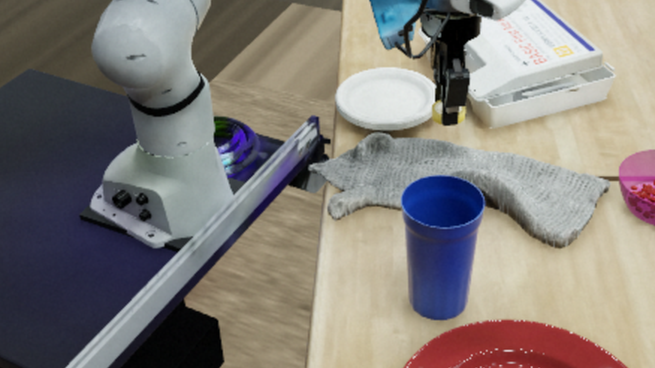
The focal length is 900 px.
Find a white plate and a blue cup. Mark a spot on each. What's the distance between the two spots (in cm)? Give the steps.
White plate: at (373, 100), depth ≈ 136.1 cm
Blue cup: at (431, 219), depth ≈ 101.6 cm
Offset across the image ≈ 15.9 cm
Depth offset = 136.1 - 101.6 = 34.5 cm
Distance = √(offset across the image² + depth offset²) = √(15.9² + 34.5²) = 38.0 cm
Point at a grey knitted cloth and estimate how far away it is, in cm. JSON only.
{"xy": [377, 163], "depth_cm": 123.6}
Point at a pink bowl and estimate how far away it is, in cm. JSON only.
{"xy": [637, 169], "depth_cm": 117.0}
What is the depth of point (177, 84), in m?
1.158
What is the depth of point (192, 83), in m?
1.183
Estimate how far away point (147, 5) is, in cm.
108.9
